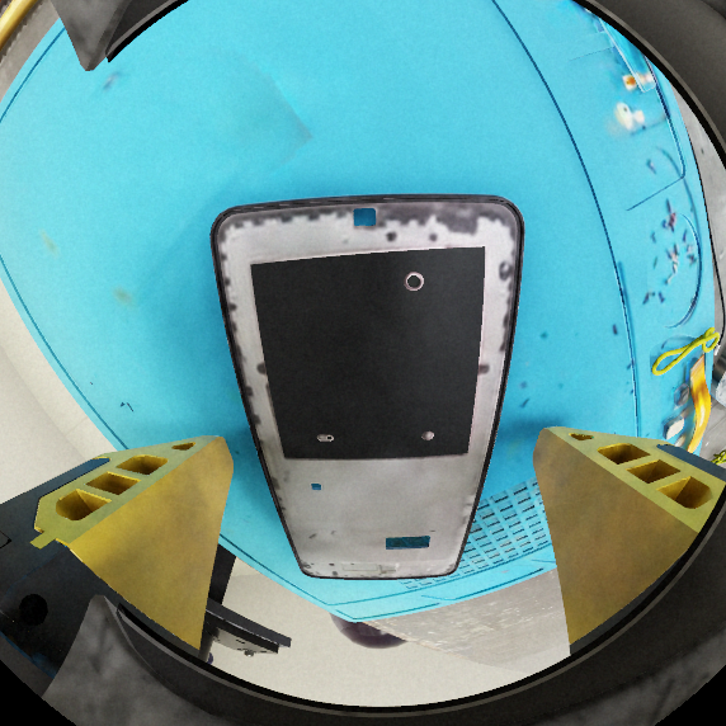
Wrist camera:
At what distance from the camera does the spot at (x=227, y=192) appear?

I'd say 0.073 meters.

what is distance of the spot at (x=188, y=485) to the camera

About 0.076 meters from the camera.

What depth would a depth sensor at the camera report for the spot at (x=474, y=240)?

0.071 meters, roughly.

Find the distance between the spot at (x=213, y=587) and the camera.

Looks like 0.267 meters.

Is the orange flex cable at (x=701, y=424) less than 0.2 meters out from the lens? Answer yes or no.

Yes

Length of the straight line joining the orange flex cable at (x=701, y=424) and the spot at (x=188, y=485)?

It's about 0.192 meters.

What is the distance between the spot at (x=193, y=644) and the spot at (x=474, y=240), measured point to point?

They're about 0.126 meters apart.

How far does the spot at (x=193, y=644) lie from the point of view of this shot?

Around 0.065 meters.

